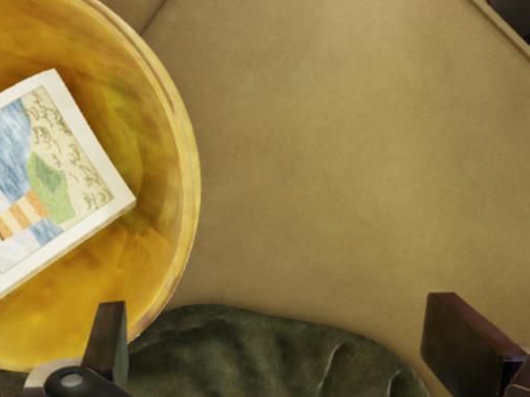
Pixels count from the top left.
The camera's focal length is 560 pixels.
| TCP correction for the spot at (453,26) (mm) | right: 212, up: 94 |
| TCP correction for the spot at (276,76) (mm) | right: 64, up: 55 |
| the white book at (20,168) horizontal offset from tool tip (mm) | left: 142 |
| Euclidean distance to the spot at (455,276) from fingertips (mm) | 423 |
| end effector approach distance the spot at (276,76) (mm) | 327 |
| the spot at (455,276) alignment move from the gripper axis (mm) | right: 243, down: 128 |
